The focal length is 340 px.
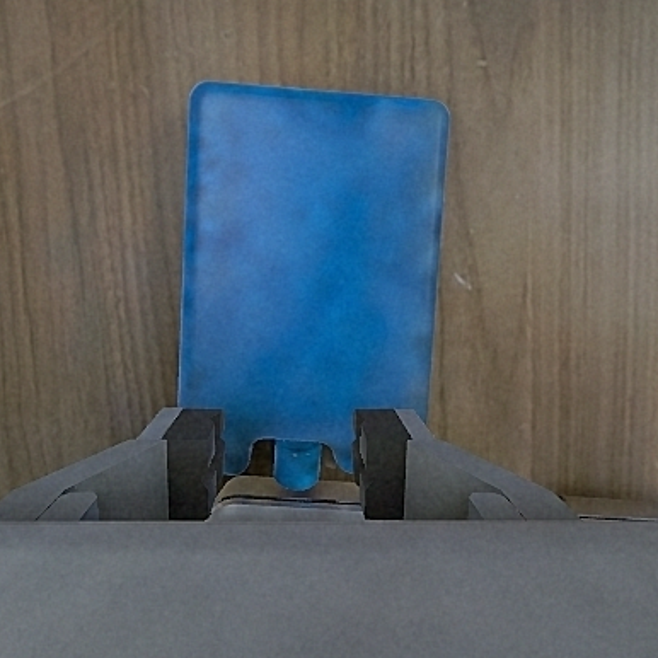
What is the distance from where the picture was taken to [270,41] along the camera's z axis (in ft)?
0.37

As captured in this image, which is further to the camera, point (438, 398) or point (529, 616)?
point (438, 398)

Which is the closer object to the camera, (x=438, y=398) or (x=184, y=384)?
(x=184, y=384)

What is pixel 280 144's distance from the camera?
0.10 m

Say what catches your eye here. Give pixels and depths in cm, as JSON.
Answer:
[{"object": "flat blue container", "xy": [295, 348], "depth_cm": 11.9}]

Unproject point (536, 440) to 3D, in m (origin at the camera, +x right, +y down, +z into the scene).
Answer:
(0.083, 0.042, 0.162)

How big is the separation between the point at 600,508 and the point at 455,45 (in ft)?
0.61

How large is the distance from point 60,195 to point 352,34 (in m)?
0.13

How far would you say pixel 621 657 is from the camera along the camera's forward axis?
0.03 m

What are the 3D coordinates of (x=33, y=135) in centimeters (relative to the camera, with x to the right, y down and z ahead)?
(-11.5, -7.5, 11.1)

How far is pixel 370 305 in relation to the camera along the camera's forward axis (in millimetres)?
119

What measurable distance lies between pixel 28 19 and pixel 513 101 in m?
0.19

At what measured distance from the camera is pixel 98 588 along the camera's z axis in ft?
0.10

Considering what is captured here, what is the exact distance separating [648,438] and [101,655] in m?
0.20

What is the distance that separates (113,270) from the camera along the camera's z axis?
0.13m

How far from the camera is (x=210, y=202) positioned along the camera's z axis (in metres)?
0.10

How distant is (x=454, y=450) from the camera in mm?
73

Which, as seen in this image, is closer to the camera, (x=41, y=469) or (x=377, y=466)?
(x=377, y=466)
